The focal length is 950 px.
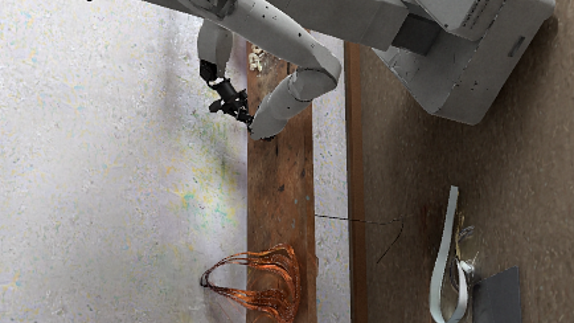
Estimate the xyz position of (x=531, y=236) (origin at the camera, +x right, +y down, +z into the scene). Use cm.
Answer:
(75.6, 23.2, 292.6)

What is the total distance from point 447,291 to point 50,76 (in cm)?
148.9

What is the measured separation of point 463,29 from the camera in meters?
2.857

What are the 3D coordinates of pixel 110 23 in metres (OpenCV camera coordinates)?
(-0.606, -0.475, 3.309)

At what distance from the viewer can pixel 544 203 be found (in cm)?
290.4

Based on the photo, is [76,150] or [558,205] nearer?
[558,205]

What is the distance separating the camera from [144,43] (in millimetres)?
3369

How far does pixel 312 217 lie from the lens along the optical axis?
3058mm

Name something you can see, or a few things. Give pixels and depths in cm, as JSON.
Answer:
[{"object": "curled white strip", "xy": [433, 293], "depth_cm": 321.1}, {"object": "copper wire hank", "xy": [291, 265], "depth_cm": 302.8}]

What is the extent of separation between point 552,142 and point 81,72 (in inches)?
60.81

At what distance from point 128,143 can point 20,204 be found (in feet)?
1.437

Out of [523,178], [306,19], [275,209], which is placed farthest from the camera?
[275,209]

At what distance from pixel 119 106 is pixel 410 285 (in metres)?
1.181

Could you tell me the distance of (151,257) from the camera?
3172mm

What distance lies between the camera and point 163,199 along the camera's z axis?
128.11 inches

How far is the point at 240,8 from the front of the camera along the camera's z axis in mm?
2449

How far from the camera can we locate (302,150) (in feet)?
10.260
